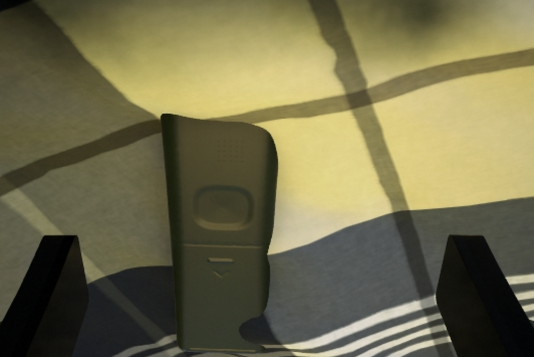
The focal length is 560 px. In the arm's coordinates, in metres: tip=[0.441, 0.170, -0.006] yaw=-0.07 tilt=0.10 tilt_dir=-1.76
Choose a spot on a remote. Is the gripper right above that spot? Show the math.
Remote: at (235, 281)
Where the gripper would land: (260, 102)
Offset right in the image ≈ -0.010 m
Offset up in the image ≈ -0.102 m
Image right, in the arm's axes = (cos(yaw), sin(yaw)) = (cos(-0.07), sin(-0.07)) = (0.998, -0.070)
Image up, in the arm's axes = (-sin(yaw), cos(yaw)) = (0.070, 0.998)
Move = offset right × image right + offset up × image up = -0.010 × (0.998, -0.070) + (-0.102) × (0.070, 0.998) = (-0.017, -0.101) m
Goal = tip + move = (0.441, 0.170) + (-0.017, -0.101) = (0.424, 0.069) m
Distance to move = √((-0.017)² + (-0.101)²) = 0.102 m
Lined up (within 0.02 m)? 0.102 ≥ 0.02, so no
